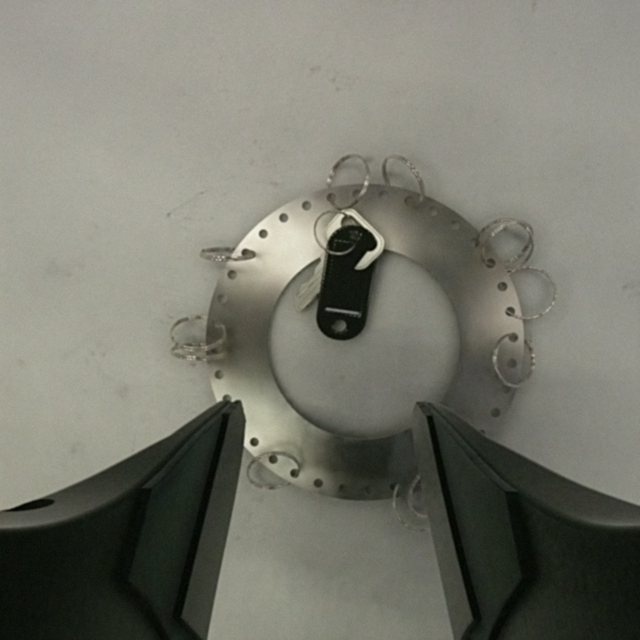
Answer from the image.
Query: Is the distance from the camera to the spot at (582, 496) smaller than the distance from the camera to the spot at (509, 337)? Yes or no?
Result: yes
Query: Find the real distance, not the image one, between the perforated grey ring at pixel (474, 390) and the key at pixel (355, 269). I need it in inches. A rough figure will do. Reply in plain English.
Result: It comes to 3 inches.
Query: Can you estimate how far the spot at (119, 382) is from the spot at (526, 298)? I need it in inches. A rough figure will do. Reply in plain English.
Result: Around 7 inches, point to point.
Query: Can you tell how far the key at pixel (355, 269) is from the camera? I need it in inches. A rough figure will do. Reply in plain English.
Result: Close to 8 inches.
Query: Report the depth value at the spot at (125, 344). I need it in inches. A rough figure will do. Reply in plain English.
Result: Estimated at 8 inches.
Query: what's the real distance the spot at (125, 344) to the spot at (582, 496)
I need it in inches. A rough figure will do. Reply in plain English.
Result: Approximately 7 inches.
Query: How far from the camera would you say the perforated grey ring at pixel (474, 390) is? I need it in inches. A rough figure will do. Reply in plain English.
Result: Somewhere near 8 inches.
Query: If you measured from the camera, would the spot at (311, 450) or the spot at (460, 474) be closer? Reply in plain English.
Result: It's the spot at (460, 474).
